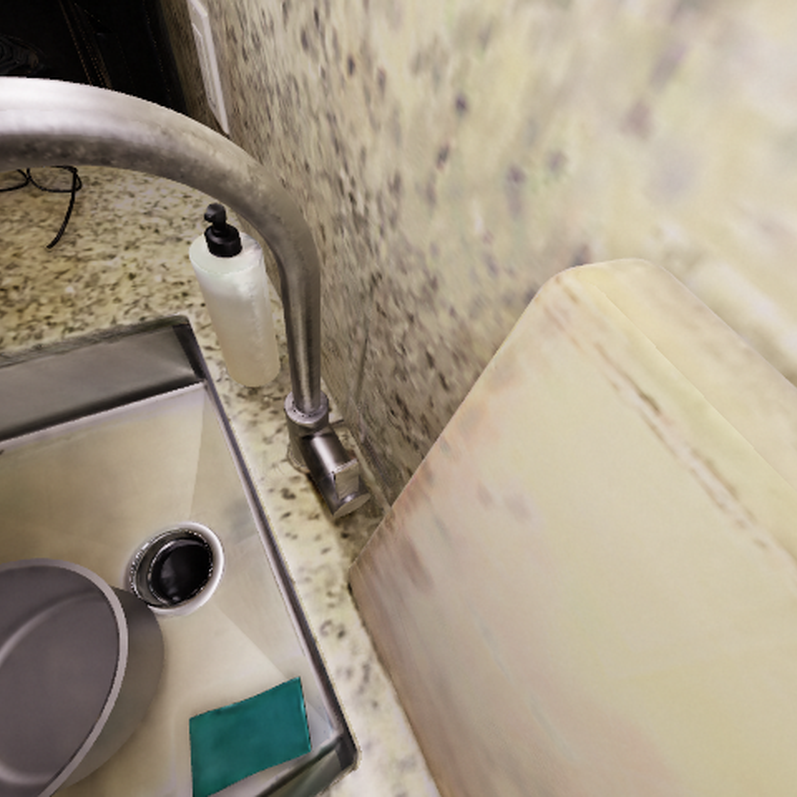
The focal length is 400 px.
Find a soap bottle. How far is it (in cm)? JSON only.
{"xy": [231, 289], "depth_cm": 35.5}
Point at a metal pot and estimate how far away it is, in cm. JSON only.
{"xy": [0, 651], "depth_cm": 43.0}
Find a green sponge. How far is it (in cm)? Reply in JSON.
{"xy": [239, 741], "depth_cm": 41.6}
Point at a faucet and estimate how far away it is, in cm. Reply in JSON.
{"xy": [304, 440], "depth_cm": 37.8}
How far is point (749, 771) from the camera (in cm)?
9.6
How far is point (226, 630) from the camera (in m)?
0.485
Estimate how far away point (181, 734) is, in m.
0.429
